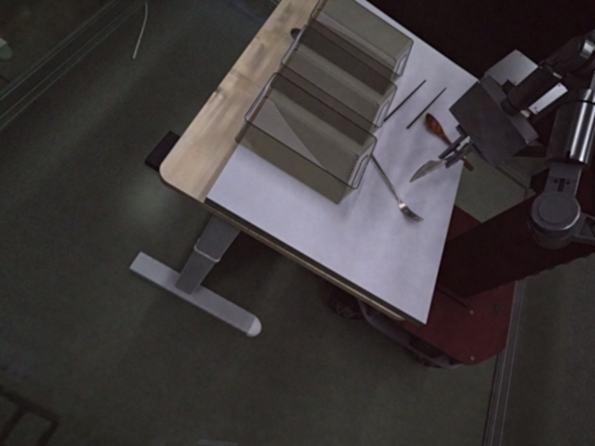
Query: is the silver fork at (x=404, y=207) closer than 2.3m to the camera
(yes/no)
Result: Yes.
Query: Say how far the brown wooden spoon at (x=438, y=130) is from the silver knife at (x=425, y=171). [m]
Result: 0.307
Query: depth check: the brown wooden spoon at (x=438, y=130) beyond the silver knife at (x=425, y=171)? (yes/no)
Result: Yes.
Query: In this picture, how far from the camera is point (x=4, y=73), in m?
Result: 1.423
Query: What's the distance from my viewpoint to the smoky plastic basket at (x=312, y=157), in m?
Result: 0.964
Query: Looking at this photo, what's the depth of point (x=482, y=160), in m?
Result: 2.198
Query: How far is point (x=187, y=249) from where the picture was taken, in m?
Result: 1.445
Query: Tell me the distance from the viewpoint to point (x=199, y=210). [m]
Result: 1.511
